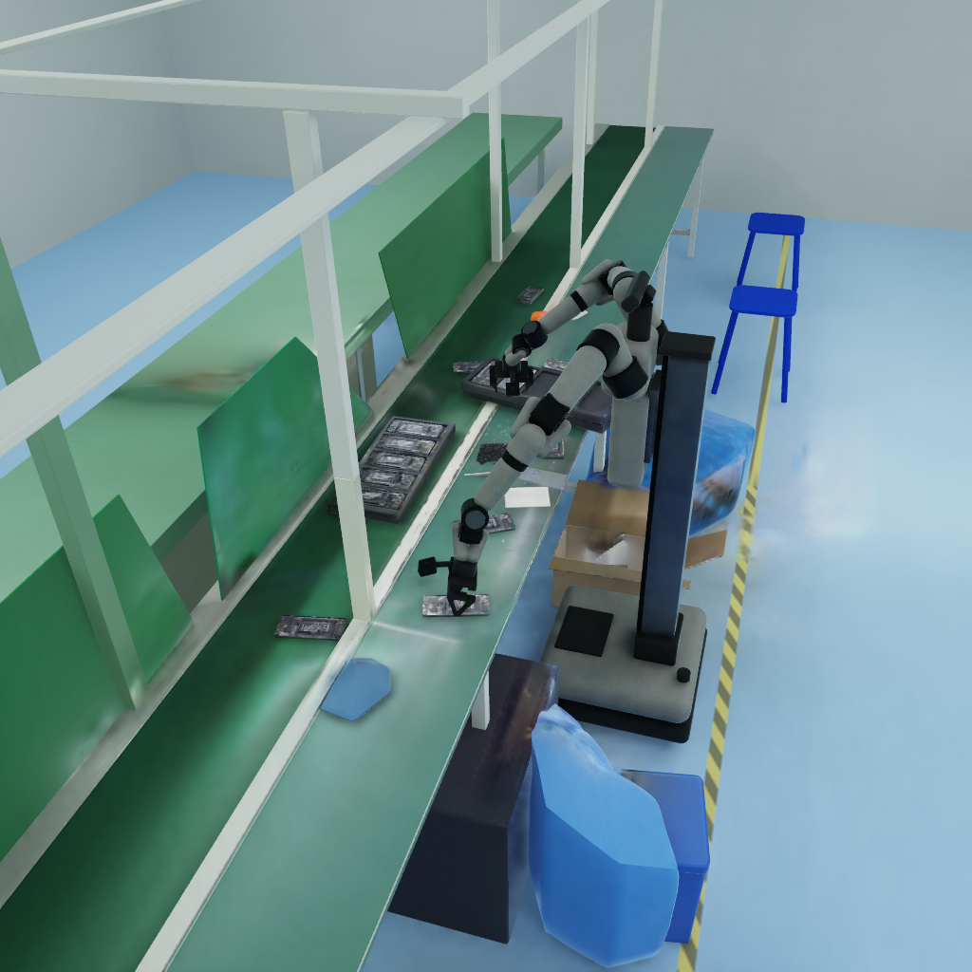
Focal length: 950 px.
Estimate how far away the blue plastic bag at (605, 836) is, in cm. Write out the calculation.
Real span ≈ 41.9 cm
Opposite edges: (528, 834), (708, 839)
Apparent span = √((708 - 528)² + (839 - 834)²) = 180 px
Distance from the camera = focal length · real span / apparent span = 950 · 41.9 / 180 = 221.1 cm
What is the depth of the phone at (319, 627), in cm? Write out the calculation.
Real span ≈ 16.5 cm
Opposite edges: (277, 626), (344, 629)
Apparent span = √((344 - 277)² + (629 - 626)²) = 67 px
Distance from the camera = focal length · real span / apparent span = 950 · 16.5 / 67 = 234.0 cm
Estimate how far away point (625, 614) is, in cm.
307.2
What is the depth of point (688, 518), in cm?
260.5
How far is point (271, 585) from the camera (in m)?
2.441
